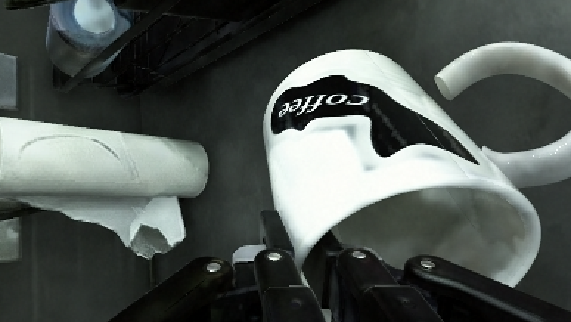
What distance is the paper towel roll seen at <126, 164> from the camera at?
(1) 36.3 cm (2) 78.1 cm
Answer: 1
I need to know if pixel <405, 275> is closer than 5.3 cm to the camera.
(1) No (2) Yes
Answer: 1
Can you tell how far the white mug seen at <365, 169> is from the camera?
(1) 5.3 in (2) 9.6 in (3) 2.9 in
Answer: 1
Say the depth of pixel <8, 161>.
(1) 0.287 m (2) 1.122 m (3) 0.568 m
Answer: 1
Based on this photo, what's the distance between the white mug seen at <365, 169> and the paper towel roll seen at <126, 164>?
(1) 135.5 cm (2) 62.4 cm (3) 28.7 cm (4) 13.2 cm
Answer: 3
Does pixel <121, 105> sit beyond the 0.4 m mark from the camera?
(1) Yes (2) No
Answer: 1
